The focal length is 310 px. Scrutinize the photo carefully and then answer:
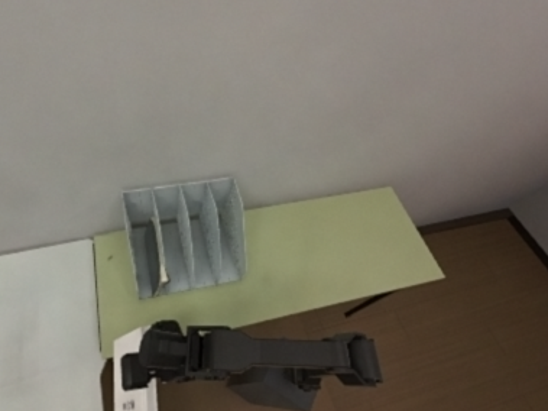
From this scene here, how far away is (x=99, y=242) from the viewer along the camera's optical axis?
942mm

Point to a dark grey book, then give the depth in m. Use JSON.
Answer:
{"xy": [158, 258], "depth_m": 0.844}

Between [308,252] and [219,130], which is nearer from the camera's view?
[219,130]

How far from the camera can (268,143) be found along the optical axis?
0.91m

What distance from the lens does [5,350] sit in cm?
72.5

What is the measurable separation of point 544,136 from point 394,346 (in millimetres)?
1163

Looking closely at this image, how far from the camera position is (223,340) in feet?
1.61

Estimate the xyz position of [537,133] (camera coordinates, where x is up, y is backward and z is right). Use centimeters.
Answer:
(28.2, -153.2, 99.4)

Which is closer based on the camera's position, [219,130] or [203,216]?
[219,130]

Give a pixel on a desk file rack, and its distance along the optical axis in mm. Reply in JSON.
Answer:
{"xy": [207, 256], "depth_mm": 1034}

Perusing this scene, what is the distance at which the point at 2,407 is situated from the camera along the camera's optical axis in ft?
2.19

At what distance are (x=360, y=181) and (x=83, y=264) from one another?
1.08 metres

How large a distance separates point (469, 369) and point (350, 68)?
5.970 feet

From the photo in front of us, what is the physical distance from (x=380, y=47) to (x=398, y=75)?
0.13 metres

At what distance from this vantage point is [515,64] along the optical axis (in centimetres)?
102.5

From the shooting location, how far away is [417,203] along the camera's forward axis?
6.007 ft

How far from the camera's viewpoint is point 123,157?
0.72 meters

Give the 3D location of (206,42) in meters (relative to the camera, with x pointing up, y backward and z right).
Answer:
(0.299, -0.567, -0.134)

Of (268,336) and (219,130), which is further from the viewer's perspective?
(268,336)
